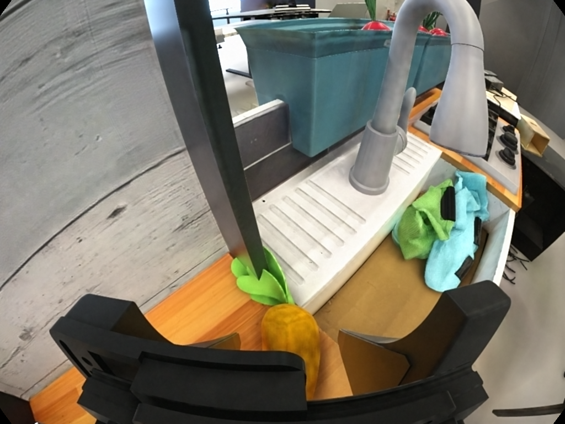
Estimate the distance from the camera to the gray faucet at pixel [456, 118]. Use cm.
Around 9.3 cm.
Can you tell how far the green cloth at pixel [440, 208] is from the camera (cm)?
I'd estimate 25.7 cm.
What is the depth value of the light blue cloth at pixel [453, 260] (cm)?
Close to 26.7 cm.
